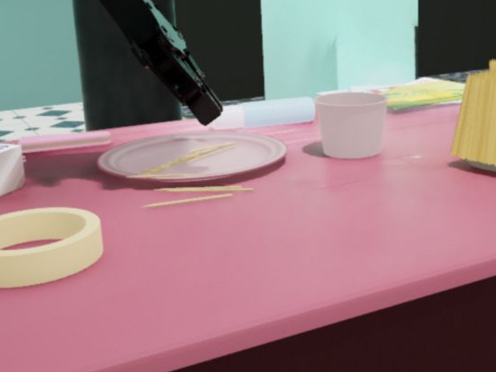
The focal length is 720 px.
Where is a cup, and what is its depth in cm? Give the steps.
Position in the image: (356, 120)
Endpoints: (319, 125), (384, 125)
Apparent span = 384 - 319 = 65 px
Real span: about 5.5 cm
Depth = focal length * real span / apparent span = 720 * 5.5 / 65 = 60.9 cm
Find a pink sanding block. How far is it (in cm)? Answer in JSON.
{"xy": [38, 143], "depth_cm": 64.9}
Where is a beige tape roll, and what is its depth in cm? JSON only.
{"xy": [79, 248], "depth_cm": 38.6}
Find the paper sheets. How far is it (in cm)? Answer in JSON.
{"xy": [413, 93], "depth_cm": 86.9}
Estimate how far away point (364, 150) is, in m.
0.602
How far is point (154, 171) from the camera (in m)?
0.571
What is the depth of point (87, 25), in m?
0.902
